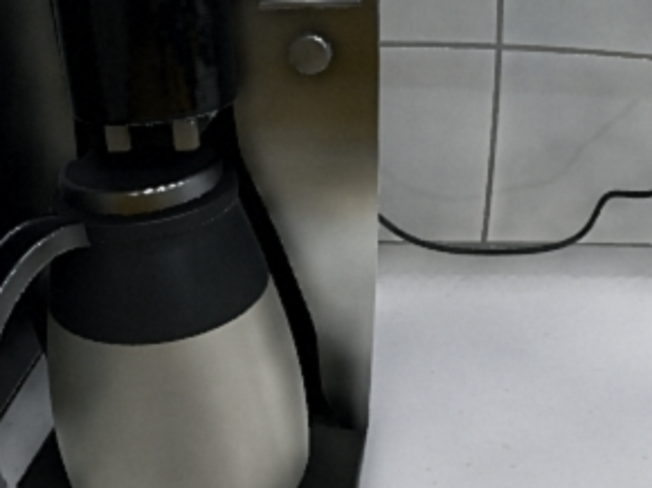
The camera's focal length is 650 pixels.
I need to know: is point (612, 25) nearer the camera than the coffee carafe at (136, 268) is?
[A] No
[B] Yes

[A] No

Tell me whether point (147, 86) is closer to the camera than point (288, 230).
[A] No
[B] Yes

[B] Yes

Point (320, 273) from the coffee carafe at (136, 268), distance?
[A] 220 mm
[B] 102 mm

[B] 102 mm

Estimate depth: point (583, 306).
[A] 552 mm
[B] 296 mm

[A] 552 mm

